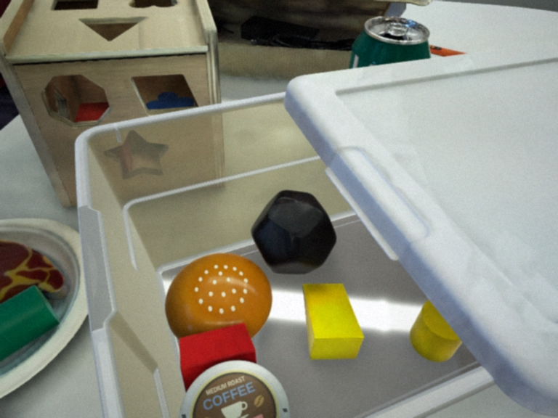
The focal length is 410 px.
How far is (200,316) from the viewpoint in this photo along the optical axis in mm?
255

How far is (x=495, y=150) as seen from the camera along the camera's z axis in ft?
0.711

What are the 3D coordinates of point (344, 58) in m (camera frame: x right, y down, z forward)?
(0.079, -0.182, 0.497)

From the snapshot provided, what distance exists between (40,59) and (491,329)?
0.935 ft

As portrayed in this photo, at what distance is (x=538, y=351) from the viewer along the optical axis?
0.439 ft

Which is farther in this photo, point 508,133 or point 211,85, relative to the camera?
point 211,85

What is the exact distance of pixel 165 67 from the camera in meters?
0.283

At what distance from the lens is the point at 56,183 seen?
1.068 ft

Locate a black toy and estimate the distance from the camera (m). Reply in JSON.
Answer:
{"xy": [308, 229], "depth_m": 0.277}

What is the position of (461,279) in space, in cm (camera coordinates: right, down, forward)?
(6.7, 2.6, 15.1)

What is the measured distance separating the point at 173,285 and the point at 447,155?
187 mm

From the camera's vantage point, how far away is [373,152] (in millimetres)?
199

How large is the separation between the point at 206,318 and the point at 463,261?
15.7 cm

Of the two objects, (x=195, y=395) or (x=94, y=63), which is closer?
(x=195, y=395)

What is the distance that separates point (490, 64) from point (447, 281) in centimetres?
20.4

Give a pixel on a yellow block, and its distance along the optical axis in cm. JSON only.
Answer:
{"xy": [328, 329], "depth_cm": 24.5}

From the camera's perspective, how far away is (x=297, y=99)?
0.226 meters

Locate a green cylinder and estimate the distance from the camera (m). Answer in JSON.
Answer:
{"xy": [14, 333], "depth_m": 0.237}

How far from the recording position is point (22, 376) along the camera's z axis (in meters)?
0.228

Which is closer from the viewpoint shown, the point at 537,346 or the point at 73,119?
the point at 537,346
